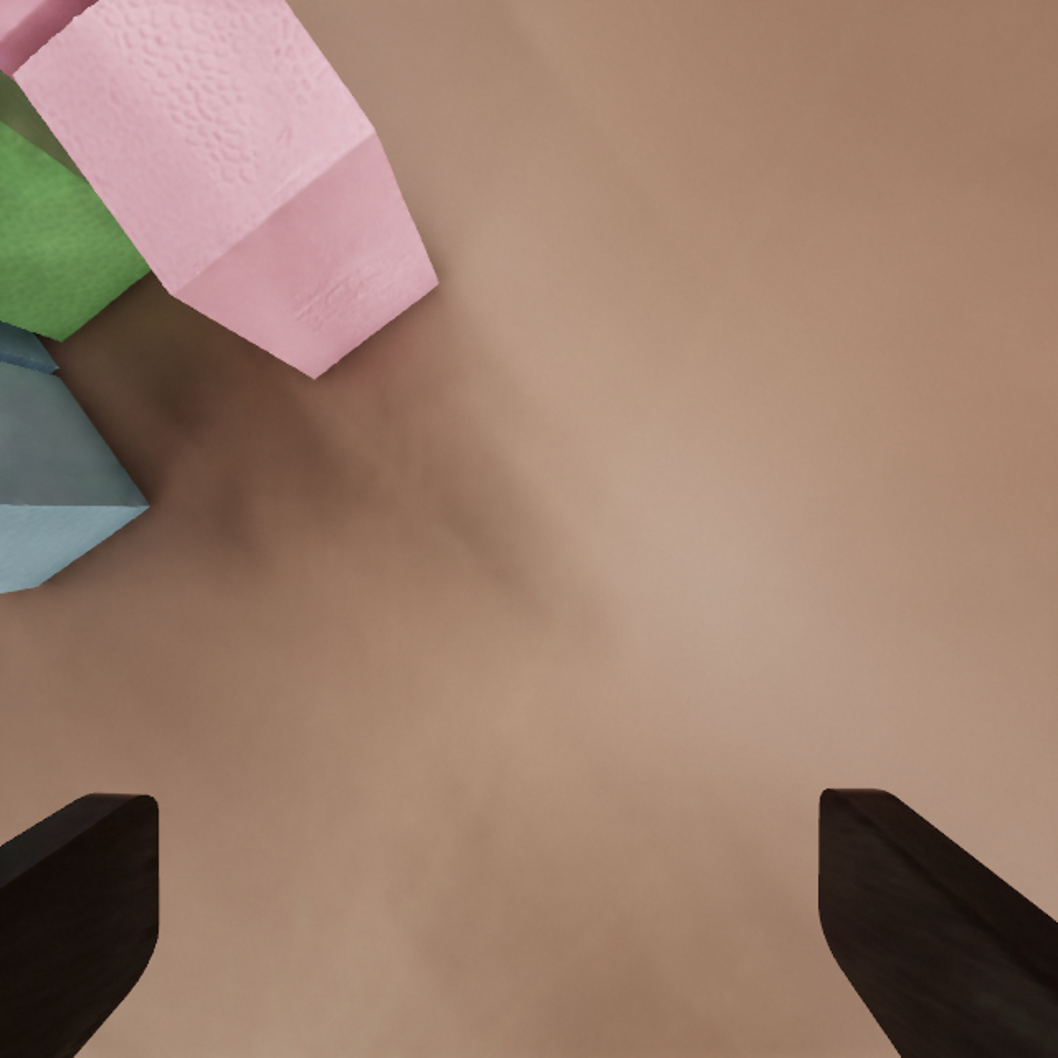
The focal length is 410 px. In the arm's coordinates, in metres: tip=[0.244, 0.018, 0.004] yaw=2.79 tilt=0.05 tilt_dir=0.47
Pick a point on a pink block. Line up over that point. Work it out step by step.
Pink block: pixel (200, 169)
Spot straight below the gripper: (527, 630)
Error right in the image ≈ -0.071 m
Error up in the image ≈ 0.125 m
Image right, in the arm's axes = (cos(yaw), sin(yaw)) = (cos(2.79), sin(2.79)) = (-0.939, 0.344)
Image up, in the arm's axes = (-sin(yaw), cos(yaw)) = (-0.344, -0.939)
Move = error right × image right + error up × image up = -0.071 × (-0.939, 0.344) + 0.125 × (-0.344, -0.939) = (0.024, -0.142) m
Target = tip + move = (0.244, 0.018) + (0.024, -0.142) = (0.268, -0.124) m
Length of the move = √(0.024² + (-0.142)²) = 0.144 m
Lined up already (within 0.02 m)? 0.144 ≥ 0.02, so no
